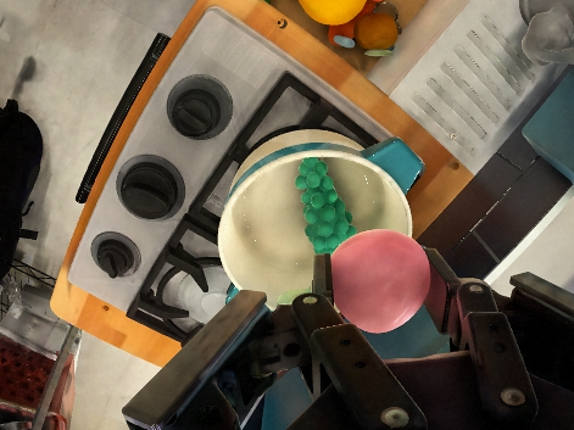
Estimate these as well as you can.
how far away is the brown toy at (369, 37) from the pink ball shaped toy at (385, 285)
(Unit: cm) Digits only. 26.4
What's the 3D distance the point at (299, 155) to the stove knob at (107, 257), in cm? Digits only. 20.1
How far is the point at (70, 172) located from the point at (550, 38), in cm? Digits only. 101.8
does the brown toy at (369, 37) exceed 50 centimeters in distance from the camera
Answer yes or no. no
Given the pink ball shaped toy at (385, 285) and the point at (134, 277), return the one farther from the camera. point at (134, 277)
